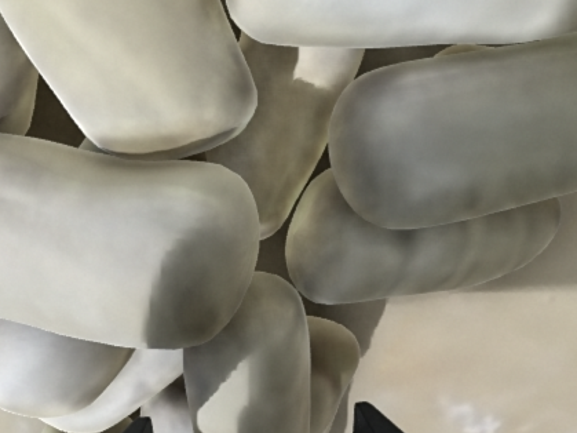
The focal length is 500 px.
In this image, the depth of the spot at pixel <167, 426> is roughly 12 cm.
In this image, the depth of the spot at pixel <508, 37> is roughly 8 cm.
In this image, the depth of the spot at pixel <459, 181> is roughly 8 cm.
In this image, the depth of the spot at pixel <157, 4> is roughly 7 cm.
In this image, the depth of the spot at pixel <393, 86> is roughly 8 cm.
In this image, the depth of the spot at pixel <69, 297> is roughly 7 cm.
